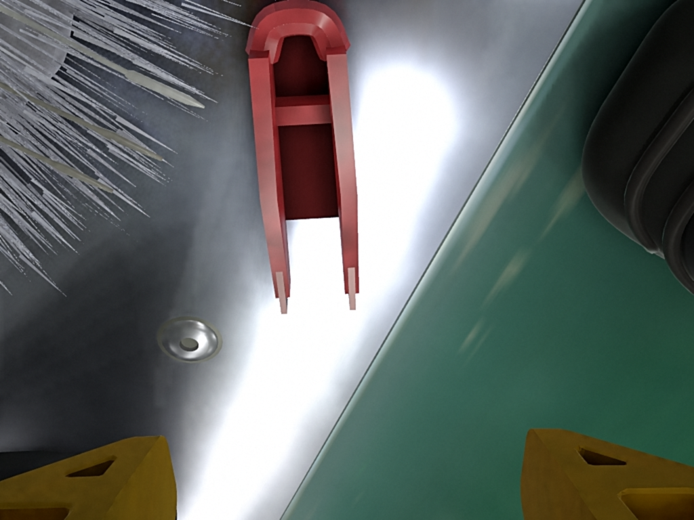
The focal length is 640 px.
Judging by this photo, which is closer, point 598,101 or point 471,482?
point 598,101

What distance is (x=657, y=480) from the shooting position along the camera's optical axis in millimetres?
74

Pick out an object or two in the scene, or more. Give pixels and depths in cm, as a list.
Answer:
- red plastic clip [318,89]: 13.1 cm

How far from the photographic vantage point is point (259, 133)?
125mm

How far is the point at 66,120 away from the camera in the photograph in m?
0.136

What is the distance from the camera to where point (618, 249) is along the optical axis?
0.196 meters

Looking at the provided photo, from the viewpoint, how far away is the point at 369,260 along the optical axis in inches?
6.38

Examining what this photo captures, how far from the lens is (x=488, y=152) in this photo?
5.73 inches

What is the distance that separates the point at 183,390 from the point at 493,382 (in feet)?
0.355

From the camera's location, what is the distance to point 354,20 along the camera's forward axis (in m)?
0.127

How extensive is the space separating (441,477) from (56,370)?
15.5cm

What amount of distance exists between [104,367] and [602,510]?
0.482ft

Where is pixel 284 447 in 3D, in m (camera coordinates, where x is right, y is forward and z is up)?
(-0.020, 0.205, -0.060)

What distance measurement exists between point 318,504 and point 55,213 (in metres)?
0.176

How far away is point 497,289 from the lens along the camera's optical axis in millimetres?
203

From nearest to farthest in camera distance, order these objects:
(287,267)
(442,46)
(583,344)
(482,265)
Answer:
(442,46), (287,267), (482,265), (583,344)

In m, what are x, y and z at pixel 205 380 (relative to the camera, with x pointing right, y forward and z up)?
(-0.041, 0.185, -0.035)

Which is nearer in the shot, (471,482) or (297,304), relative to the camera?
(297,304)
